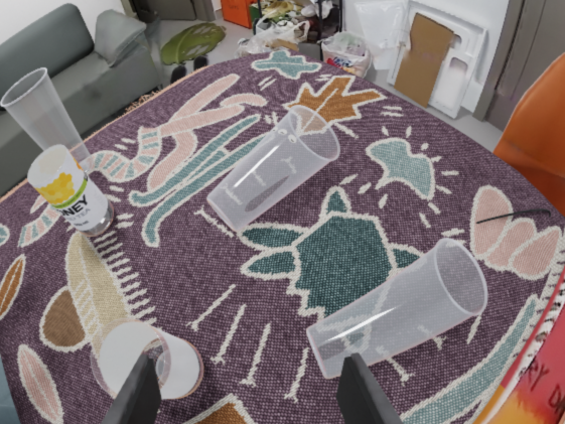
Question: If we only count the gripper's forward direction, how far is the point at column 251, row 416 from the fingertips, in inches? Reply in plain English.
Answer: Counting only the direction the gripper points, the point at column 251, row 416 is ahead of the jaw tips by 2.9 in.

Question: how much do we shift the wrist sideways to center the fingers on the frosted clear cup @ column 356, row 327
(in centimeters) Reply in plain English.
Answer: The lateral move that lines the hand up with the frosted clear cup @ column 356, row 327 is 7.9 cm right.

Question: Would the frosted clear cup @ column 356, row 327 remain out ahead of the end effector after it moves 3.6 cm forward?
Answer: Yes.

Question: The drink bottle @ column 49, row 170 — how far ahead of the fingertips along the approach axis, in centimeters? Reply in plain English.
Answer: The gripper's remaining advance to be level with the drink bottle @ column 49, row 170 is 20.4 cm.

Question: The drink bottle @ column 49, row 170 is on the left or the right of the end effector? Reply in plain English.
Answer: The drink bottle @ column 49, row 170 is positioned to the gripper's left.

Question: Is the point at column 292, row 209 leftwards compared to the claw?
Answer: No.

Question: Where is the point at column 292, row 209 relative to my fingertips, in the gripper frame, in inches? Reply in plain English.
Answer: In the end effector's own frame, reaching the point at column 292, row 209 takes a move of 2.0 in right, 1.4 in up and 8.5 in forward.

